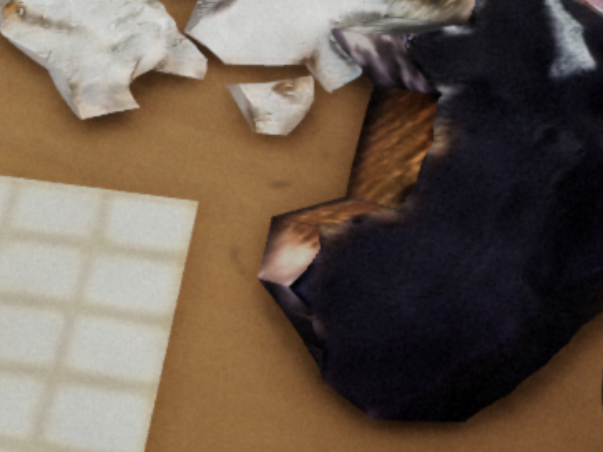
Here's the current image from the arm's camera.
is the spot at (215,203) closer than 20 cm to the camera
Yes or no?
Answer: No
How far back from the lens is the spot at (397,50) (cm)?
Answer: 48.3 cm
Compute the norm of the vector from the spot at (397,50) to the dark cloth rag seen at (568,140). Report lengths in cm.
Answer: 7.0 cm
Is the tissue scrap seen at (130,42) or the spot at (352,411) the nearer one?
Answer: The spot at (352,411)
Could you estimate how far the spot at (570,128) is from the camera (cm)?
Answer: 44.7 cm
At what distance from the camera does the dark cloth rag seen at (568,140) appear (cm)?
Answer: 44.1 cm
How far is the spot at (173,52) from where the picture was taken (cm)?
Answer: 51.1 cm
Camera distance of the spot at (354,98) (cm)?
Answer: 51.2 cm
